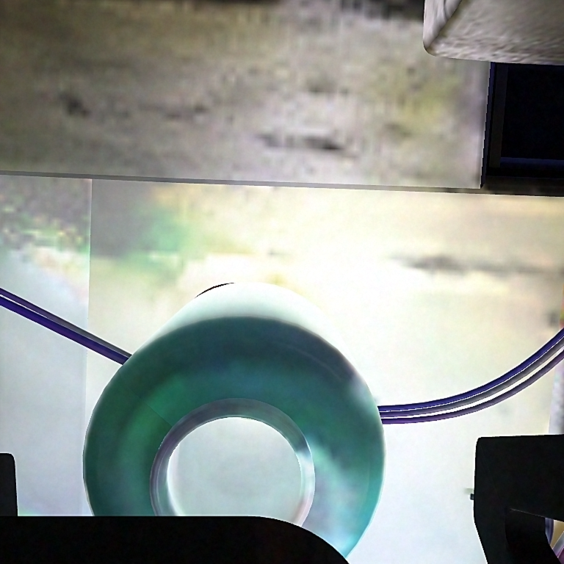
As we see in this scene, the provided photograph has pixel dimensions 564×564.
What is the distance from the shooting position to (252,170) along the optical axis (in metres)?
0.170

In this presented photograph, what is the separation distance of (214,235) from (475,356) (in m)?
0.077

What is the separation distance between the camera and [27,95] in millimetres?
167

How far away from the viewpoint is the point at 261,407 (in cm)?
10.4

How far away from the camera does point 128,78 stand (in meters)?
0.167

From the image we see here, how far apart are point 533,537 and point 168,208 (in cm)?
11.6

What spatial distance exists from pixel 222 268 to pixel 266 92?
47mm

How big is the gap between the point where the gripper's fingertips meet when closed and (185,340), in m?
0.026

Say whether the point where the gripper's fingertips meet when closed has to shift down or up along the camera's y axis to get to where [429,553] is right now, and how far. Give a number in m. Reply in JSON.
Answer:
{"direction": "down", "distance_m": 0.042}

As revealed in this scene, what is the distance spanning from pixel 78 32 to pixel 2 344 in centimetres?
8.4

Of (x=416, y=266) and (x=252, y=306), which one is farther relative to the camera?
(x=416, y=266)

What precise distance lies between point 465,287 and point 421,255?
1.5 cm

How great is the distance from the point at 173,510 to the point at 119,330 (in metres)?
0.075

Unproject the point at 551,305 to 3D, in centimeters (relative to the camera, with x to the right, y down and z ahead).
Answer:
(7.2, 0.6, 17.4)

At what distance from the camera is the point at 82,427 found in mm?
177

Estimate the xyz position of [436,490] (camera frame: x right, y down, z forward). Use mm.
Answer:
(43, 58, 180)

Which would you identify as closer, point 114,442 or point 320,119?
point 114,442

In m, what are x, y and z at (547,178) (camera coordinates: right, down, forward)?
(0.071, -0.028, 0.174)

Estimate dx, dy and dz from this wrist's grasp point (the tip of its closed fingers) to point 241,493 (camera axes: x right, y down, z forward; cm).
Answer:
(-0.2, 0.8, 1.9)

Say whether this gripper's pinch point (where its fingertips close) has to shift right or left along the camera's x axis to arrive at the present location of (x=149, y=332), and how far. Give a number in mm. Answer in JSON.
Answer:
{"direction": "left", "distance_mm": 29}

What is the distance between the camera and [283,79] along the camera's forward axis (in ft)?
0.548

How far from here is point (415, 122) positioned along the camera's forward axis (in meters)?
0.169

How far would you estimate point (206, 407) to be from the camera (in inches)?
4.13

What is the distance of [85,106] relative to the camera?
0.549 feet

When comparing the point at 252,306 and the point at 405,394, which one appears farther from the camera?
the point at 405,394
